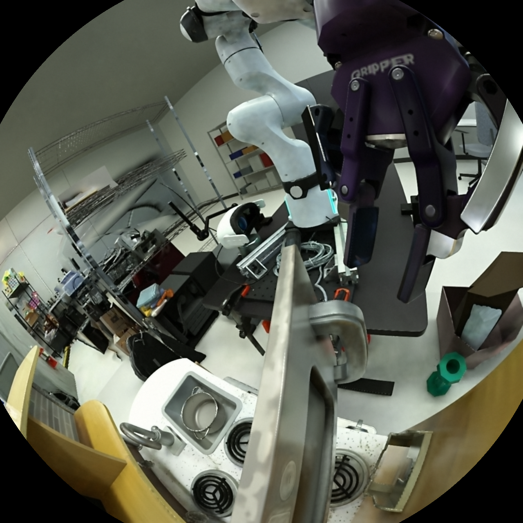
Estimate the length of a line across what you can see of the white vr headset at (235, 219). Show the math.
True size: about 10.9 cm
Endpoints: (224, 215), (253, 227)
Size in the image = sqrt((253 - 224)^2 + (227 - 215)^2) = 31 px
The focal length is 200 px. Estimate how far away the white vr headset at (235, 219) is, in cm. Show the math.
Depth = focal length * true size / size in the image = 200 * 10.9 / 31 = 70.3 cm
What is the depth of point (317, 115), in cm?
10.2
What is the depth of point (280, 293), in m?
0.092
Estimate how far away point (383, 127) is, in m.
0.066
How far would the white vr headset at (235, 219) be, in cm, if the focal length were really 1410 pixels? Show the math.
Depth = focal length * true size / size in the image = 1410 * 10.9 / 31 = 495.8 cm
